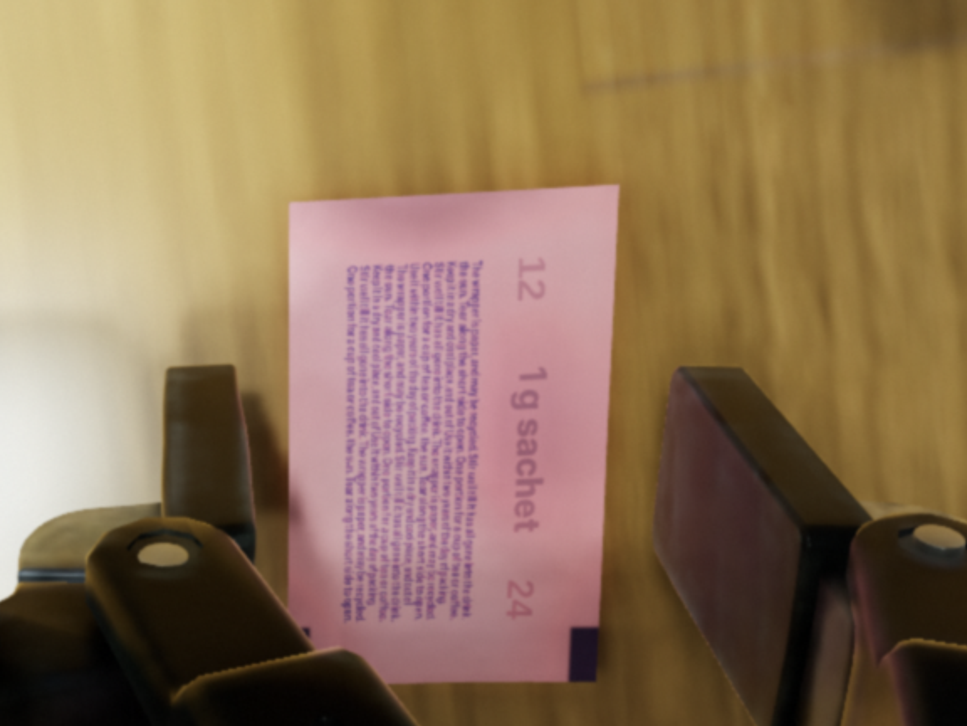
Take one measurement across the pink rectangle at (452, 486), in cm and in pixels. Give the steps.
Real size ≈ 5.3 cm
Edges: (452, 682), (454, 193)
Size in pixels = sqrt((454 - 452)^2 + (682 - 193)^2) = 489 px
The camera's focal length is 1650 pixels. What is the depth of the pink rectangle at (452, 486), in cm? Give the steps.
Depth = focal length * real size / size in pixels = 1650 * 5.3 / 489 = 17.9 cm
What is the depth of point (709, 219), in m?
0.178
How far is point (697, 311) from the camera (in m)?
0.179
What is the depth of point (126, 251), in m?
0.174
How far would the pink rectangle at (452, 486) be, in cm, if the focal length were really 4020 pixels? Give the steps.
Depth = focal length * real size / size in pixels = 4020 * 5.3 / 489 = 43.6 cm
